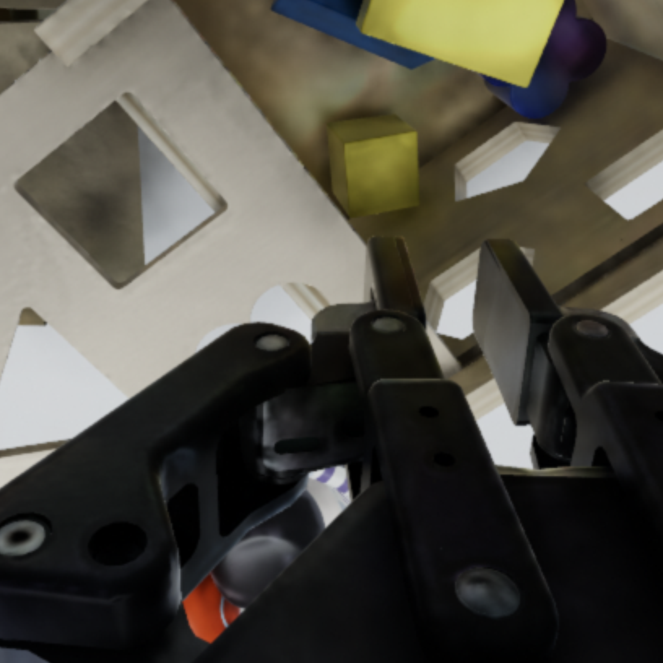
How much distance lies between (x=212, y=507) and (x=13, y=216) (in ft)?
0.339

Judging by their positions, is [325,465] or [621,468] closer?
[621,468]

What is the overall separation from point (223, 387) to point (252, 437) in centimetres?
1.7

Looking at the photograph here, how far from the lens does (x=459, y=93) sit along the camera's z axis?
307 mm

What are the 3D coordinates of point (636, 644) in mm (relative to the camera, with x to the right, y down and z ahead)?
(28, 29, 76)

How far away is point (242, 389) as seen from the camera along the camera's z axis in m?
0.107

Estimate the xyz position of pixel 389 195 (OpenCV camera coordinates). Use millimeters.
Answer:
(21, -50, 292)

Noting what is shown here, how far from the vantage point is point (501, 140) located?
0.302m

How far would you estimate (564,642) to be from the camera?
0.075m

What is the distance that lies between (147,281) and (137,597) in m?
0.123

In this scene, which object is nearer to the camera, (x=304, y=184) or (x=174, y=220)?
(x=304, y=184)

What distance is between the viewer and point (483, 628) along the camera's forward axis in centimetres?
6.8

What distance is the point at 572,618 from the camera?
0.078 m

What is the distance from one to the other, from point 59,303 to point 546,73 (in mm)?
184

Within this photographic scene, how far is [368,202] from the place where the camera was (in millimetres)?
291

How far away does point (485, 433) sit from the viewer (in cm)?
40.2

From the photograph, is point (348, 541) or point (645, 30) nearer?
point (348, 541)
